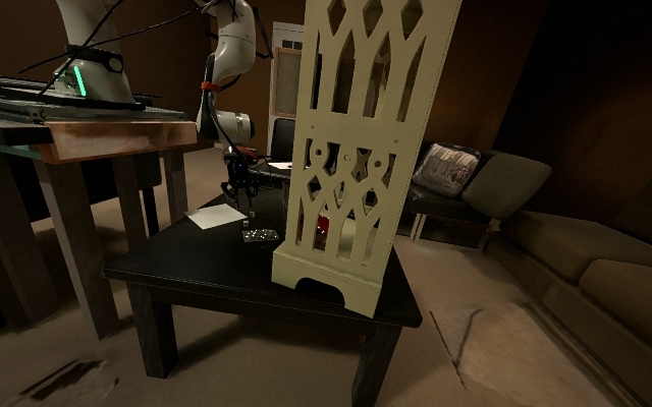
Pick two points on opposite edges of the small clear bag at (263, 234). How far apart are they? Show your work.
True span ≈ 10.8 cm
Opposite edges: (243, 236), (276, 233)
Span in pixels = sqrt((276 - 243)^2 + (236 - 233)^2) = 33 px
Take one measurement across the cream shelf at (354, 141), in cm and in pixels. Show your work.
True span ≈ 23.9 cm
Opposite edges: (295, 125), (416, 159)
Span in pixels = sqrt((416 - 295)^2 + (159 - 125)^2) = 126 px
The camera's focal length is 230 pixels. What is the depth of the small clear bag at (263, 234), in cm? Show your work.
Depth = focal length * true span / span in pixels = 230 * 10.8 / 33 = 75.3 cm
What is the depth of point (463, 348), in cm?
100.4
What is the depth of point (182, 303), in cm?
61.6
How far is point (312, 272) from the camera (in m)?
0.540
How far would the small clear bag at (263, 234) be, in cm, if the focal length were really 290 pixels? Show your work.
Depth = focal length * true span / span in pixels = 290 * 10.8 / 33 = 94.9 cm
